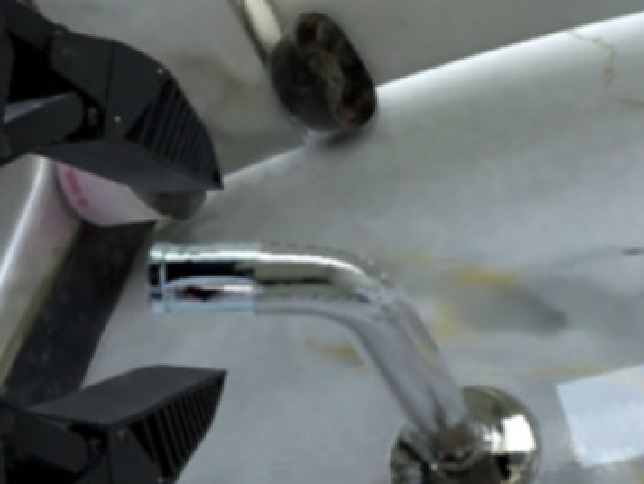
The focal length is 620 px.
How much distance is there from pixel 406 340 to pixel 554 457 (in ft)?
0.315

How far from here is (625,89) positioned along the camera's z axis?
0.413 meters

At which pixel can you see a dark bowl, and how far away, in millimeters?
[309,51], 526 millimeters

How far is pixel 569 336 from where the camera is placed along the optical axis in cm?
28.1

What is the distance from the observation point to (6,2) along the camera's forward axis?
0.313 ft

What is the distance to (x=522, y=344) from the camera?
0.292 meters

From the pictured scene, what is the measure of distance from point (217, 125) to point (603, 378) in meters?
0.421

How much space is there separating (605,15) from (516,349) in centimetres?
38.0

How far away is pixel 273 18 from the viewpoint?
0.547m

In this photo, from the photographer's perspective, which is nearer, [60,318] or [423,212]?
[423,212]

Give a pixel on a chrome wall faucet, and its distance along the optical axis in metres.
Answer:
(444, 466), 0.247 metres

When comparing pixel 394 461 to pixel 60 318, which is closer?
pixel 394 461

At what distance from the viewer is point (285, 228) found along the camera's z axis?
18.74 inches

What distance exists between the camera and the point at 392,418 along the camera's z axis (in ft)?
0.974

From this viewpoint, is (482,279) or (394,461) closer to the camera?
(394,461)

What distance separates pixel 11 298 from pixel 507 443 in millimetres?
356

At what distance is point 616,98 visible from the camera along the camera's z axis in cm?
40.9

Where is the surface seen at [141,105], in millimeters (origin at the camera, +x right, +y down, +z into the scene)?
(-43, -32, 138)

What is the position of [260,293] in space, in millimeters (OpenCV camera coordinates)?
(-19, 16, 191)
